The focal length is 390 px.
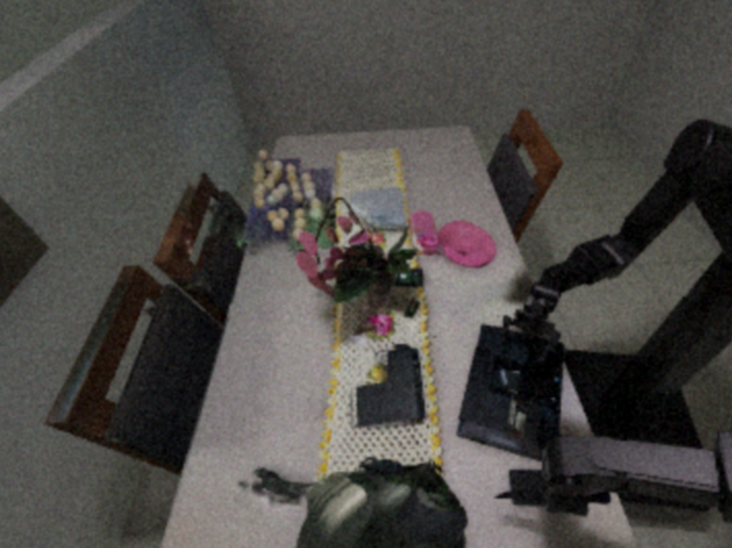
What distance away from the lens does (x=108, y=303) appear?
3.591ft

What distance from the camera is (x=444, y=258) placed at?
4.532ft

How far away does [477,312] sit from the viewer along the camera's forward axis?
1.21 metres

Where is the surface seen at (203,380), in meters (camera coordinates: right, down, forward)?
(-0.489, 0.330, 1.253)

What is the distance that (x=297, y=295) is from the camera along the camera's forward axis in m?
1.33

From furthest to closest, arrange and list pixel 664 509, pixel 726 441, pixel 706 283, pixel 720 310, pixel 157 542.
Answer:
pixel 157 542 > pixel 664 509 > pixel 706 283 > pixel 720 310 > pixel 726 441

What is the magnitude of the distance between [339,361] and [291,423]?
207mm

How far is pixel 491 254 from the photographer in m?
1.34

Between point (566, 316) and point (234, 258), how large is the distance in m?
1.71

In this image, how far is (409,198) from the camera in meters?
1.64

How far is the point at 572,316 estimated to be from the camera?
2058 mm

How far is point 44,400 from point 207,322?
1.772ft

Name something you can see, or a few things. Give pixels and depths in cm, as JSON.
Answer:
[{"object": "vase", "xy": [376, 270], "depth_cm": 110.2}, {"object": "cream crocheted table runner", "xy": [413, 441], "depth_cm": 95.1}, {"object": "dark green backpack", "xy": [401, 530], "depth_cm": 63.7}]

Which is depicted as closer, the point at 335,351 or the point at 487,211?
the point at 335,351

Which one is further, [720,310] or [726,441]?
[720,310]

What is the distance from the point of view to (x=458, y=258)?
4.395ft

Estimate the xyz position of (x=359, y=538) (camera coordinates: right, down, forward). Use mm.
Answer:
(-7, 449, 651)

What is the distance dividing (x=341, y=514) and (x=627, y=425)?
1.17 meters
